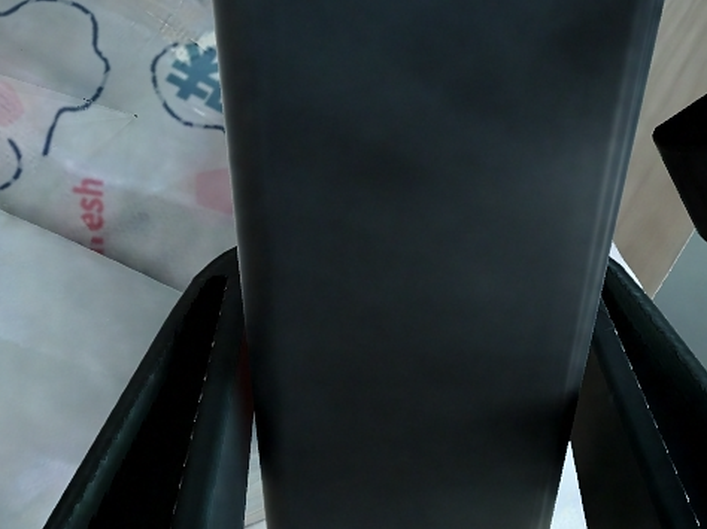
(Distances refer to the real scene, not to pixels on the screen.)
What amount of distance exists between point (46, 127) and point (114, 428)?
0.855 feet

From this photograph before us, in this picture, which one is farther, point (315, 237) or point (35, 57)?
point (35, 57)

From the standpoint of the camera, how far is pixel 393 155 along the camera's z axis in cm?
7.6

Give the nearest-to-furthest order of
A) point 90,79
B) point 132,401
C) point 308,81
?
point 308,81 → point 132,401 → point 90,79

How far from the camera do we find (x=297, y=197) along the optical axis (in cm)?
7.9

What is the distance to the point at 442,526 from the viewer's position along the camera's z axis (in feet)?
0.359

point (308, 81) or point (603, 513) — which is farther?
point (603, 513)

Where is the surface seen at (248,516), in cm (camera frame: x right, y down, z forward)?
(-2.3, 5.5, 20.7)

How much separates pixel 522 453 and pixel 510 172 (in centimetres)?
3.7

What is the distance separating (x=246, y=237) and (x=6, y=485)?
0.187 m

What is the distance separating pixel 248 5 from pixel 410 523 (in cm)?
6.5

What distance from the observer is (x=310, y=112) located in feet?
0.241

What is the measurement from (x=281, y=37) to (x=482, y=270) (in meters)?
0.028

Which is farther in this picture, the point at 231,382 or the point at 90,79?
the point at 90,79

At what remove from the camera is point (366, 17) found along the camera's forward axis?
6.8cm

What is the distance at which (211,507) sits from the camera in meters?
0.082

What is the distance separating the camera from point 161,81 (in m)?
0.339

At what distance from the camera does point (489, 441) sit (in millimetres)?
100

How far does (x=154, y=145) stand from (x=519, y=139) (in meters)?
0.273

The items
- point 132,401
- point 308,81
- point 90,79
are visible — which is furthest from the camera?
point 90,79

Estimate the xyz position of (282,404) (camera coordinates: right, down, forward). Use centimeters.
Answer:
(-0.7, 1.4, 9.6)

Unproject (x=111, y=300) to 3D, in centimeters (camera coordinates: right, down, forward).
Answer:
(-7.6, 1.1, 29.4)

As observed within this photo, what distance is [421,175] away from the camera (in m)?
0.077
